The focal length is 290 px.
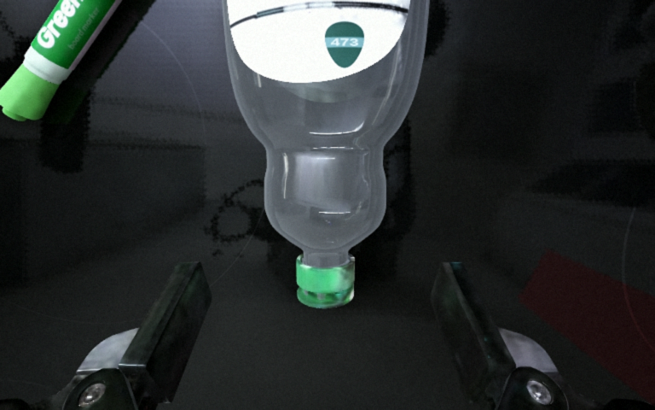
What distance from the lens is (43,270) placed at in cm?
18.1

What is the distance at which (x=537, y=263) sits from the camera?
0.18 m

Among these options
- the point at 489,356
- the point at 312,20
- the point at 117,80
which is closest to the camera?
the point at 489,356

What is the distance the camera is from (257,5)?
0.11 metres

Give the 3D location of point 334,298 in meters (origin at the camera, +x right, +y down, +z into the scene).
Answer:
(0.003, 0.045, 0.141)

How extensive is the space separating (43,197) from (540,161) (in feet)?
0.95

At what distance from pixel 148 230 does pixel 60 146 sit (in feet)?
0.22

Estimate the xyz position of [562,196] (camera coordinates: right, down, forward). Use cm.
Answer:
(13.7, -0.5, 17.1)

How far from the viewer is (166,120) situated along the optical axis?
0.17 meters

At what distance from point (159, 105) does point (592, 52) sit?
9.34 inches

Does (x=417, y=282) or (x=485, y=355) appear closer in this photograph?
(x=485, y=355)

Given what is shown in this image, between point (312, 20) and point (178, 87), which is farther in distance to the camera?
point (178, 87)

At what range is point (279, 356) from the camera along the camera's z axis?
19.0 cm

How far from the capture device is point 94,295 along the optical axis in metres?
0.18

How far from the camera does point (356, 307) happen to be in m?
0.18

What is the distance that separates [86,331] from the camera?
0.19m

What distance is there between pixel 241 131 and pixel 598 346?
0.849ft
